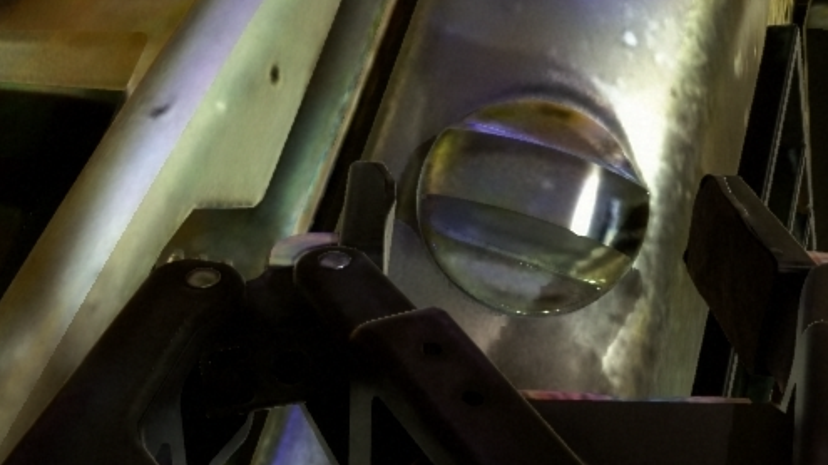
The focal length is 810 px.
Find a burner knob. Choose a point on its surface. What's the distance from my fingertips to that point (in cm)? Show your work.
Where the fingertips would meet: at (534, 199), depth ≈ 16.9 cm
Burner knob: at (581, 216), depth ≈ 16.3 cm
Forward = object depth - fingertip depth = 16.3 - 16.9 = -0.6 cm
Right of the fingertips ≈ 0.9 cm
Down from the fingertips ≈ 0.3 cm
Distance = √(forward² + right² + down²) = √((-0.6)² + 0.9² + 0.3²) = 1.1 cm
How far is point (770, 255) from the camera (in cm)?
12.9
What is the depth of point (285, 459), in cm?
16.2
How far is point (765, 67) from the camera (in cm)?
24.6
